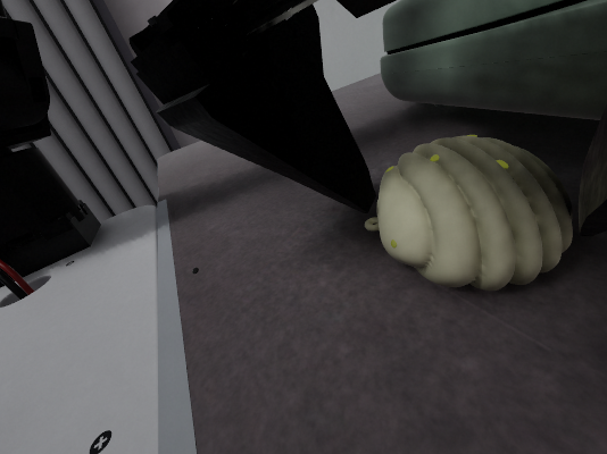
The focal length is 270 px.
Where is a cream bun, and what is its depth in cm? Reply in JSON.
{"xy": [490, 193], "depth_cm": 6.6}
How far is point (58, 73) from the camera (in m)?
0.867
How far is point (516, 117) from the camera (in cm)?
17.3
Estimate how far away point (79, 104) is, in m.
0.909
